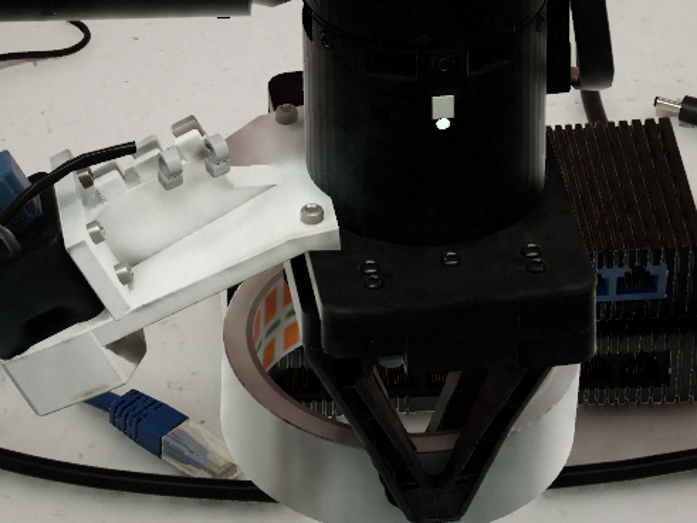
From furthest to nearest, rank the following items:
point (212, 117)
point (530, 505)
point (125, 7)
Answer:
point (212, 117)
point (530, 505)
point (125, 7)

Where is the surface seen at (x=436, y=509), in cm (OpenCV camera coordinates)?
(2.2, 6.2, 110.7)

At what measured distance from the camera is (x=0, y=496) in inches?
50.26

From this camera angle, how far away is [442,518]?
1109 millimetres

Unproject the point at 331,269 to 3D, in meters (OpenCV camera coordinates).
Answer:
(-0.004, 0.002, 1.027)

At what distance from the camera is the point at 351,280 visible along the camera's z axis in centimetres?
102.4

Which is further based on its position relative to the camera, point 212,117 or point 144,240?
point 212,117

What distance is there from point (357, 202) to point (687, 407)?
0.991 ft

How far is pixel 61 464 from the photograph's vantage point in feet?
4.19

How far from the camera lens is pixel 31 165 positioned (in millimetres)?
1411

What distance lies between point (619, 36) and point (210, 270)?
0.46 m

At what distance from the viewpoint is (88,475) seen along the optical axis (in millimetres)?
1275

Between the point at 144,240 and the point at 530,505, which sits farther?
the point at 530,505

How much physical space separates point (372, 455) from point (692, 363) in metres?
0.24

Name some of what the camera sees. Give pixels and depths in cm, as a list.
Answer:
- power cord (24, 54): 145.4 cm
- black ethernet cable (243, 488): 127.1 cm
- blue network lead plug (159, 421): 128.9 cm

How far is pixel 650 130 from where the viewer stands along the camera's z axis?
4.376 feet

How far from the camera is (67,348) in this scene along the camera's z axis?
1049 mm

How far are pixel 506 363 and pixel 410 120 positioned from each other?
0.06m
